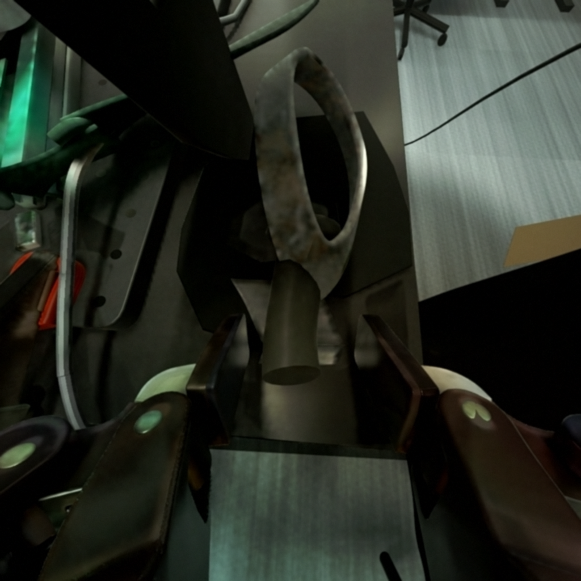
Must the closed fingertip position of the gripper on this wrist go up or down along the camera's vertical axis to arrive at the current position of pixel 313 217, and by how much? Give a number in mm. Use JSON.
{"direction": "up", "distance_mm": 46}

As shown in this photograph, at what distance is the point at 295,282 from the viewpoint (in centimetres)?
8.9

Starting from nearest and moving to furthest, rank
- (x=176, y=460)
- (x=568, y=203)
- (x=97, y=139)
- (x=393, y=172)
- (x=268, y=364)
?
(x=176, y=460) < (x=268, y=364) < (x=97, y=139) < (x=393, y=172) < (x=568, y=203)

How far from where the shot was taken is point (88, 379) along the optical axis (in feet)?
0.343

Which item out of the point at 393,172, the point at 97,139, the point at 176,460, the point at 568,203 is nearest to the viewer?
the point at 176,460

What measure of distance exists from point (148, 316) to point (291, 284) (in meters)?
0.083

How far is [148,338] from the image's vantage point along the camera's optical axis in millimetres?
111

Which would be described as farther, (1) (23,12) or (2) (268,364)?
(1) (23,12)

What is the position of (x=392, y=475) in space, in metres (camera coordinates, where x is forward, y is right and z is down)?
(0.799, 0.390, 0.709)

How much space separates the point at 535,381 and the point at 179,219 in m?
0.639

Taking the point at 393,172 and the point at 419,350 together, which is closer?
the point at 419,350

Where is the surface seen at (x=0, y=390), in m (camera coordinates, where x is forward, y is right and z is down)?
(0.083, -0.116, 0.040)

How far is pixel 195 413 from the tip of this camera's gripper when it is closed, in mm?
47

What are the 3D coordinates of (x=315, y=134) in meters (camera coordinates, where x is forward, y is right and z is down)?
(0.145, 0.018, -0.108)

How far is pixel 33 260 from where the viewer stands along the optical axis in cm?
9.7

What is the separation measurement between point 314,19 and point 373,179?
18.5cm

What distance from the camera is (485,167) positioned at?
1218 mm

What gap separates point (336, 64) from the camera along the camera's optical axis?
17.3 centimetres

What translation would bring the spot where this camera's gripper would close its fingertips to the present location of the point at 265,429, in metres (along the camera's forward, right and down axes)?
(0.013, -0.017, 0.050)

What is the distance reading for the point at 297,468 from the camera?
2.630 ft

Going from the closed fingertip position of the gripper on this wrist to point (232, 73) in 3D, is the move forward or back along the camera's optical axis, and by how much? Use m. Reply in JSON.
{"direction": "forward", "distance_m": 0.018}

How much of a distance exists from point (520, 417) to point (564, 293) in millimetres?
272

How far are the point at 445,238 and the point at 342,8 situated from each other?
3.839ft

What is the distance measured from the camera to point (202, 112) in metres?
0.077

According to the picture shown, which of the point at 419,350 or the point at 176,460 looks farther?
the point at 419,350

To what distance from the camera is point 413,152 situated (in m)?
1.241

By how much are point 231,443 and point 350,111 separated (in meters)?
1.031
